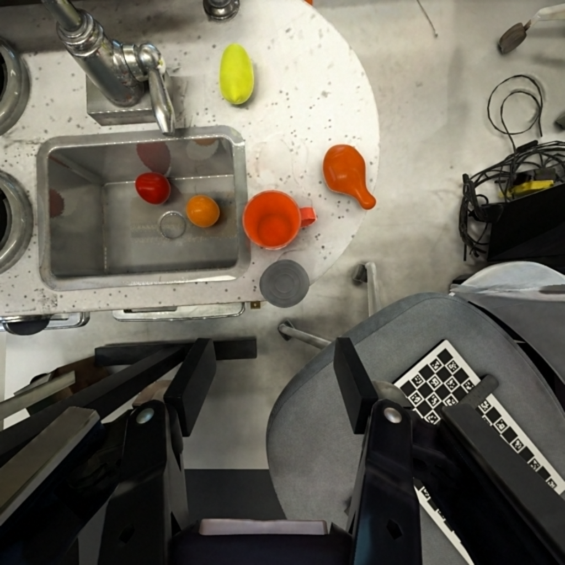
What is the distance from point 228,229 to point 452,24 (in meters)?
1.315

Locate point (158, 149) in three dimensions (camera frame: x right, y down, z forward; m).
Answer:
(-0.157, -0.168, 0.262)

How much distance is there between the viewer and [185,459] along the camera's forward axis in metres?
0.790

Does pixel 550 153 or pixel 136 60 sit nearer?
pixel 136 60

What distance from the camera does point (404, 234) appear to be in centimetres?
80.3

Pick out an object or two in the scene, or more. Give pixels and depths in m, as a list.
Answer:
- black semicircular knob (17, 328): 0.288 m
- tap lever (152, 59): 0.202 m
- yellow lemon (234, 85): 0.220 m
- grey cylinder (284, 277): 0.183 m
- orange fruit (201, 217): 0.279 m
- orange-red cup (262, 225): 0.242 m

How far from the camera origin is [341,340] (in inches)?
4.07

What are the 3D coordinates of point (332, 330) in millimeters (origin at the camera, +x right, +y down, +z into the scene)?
(194, 185, 796)

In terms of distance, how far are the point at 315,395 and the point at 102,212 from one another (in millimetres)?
437

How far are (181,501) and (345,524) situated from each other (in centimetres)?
44.9

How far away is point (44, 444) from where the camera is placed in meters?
0.055

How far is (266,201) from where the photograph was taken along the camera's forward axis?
0.719 feet

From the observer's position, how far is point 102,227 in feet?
1.030

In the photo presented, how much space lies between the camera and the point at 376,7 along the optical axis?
832 mm

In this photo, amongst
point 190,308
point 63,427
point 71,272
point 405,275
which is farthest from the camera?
point 405,275

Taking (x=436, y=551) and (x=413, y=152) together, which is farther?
(x=413, y=152)

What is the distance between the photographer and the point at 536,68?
81.5 centimetres

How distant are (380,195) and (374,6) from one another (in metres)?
0.769
